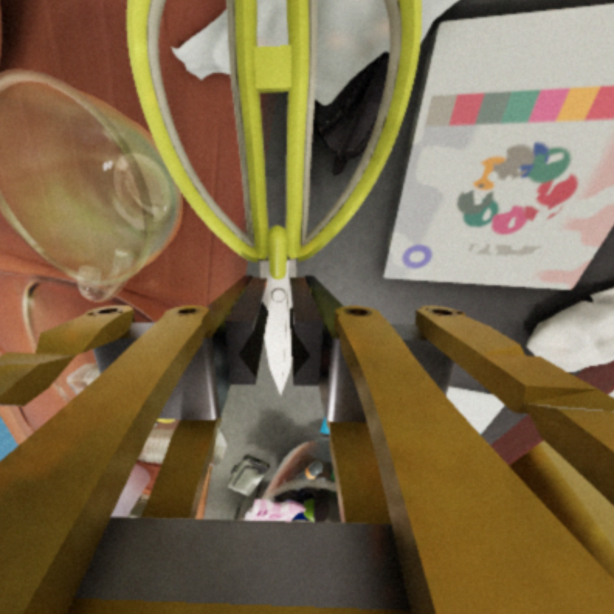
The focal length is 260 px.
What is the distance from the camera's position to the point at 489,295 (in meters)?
0.227

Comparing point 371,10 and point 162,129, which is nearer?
point 162,129

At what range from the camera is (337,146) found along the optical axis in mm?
183

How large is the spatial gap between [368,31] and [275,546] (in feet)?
0.649

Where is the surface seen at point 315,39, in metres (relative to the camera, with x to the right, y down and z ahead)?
(0.000, -0.084, 0.095)

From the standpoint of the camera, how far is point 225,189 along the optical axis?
20.9cm

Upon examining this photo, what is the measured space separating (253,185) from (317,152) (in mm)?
106

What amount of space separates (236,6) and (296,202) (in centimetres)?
5.7

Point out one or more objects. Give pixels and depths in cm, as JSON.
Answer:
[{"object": "yellow-green handled scissors", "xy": [276, 72], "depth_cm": 9.6}, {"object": "flat rectangular box", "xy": [527, 158], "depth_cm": 17.7}, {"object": "glass cup", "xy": [106, 231], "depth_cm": 20.7}]

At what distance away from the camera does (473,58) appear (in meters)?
0.161

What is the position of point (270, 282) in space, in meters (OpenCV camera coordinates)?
(-0.021, -0.010, 0.131)

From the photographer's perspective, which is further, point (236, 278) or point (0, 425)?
point (0, 425)

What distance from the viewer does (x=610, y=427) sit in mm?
27

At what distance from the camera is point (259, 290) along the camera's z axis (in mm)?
103

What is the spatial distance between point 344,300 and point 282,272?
0.397 feet

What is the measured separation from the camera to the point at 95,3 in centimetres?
16.9

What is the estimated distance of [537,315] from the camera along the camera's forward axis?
0.231m

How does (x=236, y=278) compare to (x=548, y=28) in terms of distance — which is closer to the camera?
(x=548, y=28)
